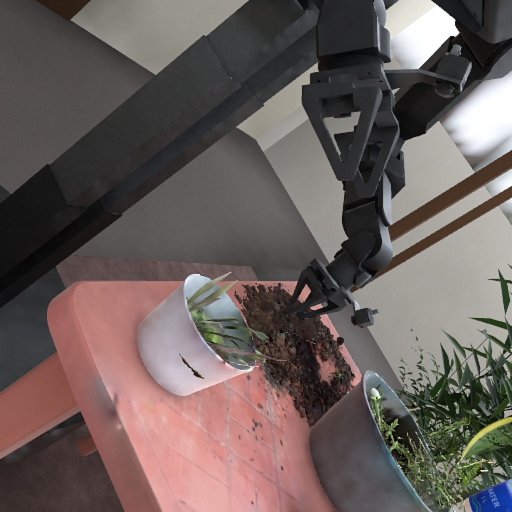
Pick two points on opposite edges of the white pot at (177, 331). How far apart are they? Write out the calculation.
Real span ≈ 10.4 cm
Edges: (172, 293), (226, 379)
Span in the image = √((226 − 172)² + (379 − 293)²) = 102 px
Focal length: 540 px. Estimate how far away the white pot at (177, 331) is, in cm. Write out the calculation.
Distance = focal length × real span ÷ span in the image = 540 × 10.4 ÷ 102 = 55.1 cm
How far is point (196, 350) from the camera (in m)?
0.528
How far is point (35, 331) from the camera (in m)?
1.144
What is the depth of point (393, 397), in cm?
87.1
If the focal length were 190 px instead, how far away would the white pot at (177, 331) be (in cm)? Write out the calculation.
Distance = focal length × real span ÷ span in the image = 190 × 10.4 ÷ 102 = 19.4 cm
